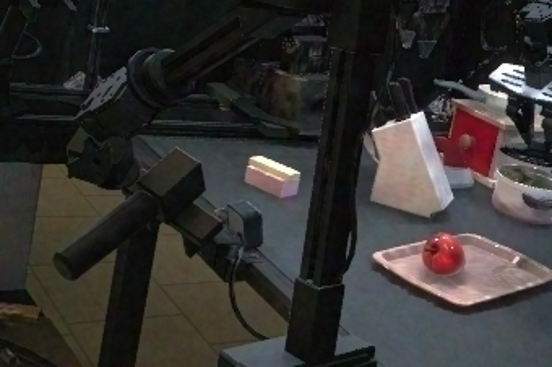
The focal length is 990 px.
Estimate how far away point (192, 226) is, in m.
0.86
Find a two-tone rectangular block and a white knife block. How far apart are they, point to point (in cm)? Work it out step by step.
Two-tone rectangular block: at (258, 171), depth ≈ 137.3 cm
White knife block: at (414, 172), depth ≈ 139.3 cm
Gap across the image ≈ 21.7 cm
Depth gap = 139.3 − 137.3 = 2.0 cm
Distance = √(gap across the image² + depth gap²) = √(21.7² + 2.0²) = 21.8 cm
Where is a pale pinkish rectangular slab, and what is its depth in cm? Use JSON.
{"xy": [479, 284], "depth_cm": 119.2}
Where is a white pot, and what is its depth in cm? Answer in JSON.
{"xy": [520, 195], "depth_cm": 147.4}
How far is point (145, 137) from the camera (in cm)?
149.9
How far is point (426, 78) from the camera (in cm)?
203.5
